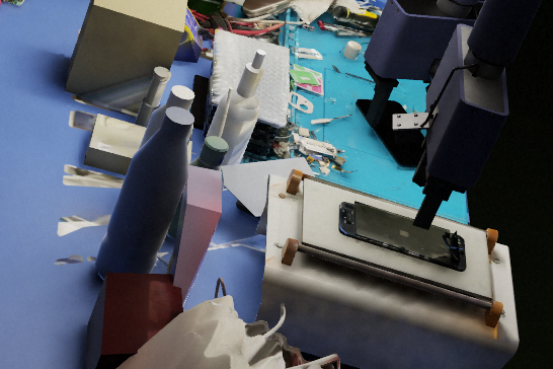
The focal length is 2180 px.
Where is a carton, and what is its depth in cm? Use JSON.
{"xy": [105, 73], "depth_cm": 234.4}
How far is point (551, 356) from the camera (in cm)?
359.1
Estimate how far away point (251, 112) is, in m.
2.269
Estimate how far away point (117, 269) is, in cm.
207.8
